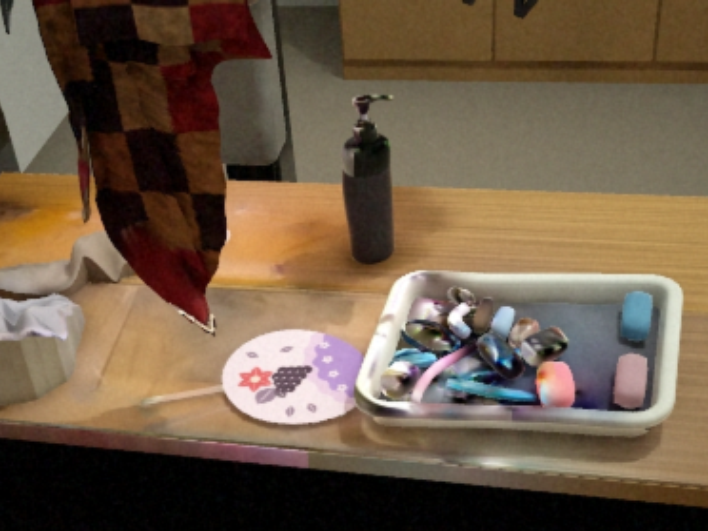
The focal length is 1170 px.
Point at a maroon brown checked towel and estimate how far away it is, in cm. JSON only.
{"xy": [155, 204], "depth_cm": 124.4}
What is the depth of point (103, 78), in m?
1.142
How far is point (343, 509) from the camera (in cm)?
141.9
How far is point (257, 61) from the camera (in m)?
1.790
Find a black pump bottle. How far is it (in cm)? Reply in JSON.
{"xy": [375, 193], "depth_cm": 149.1}
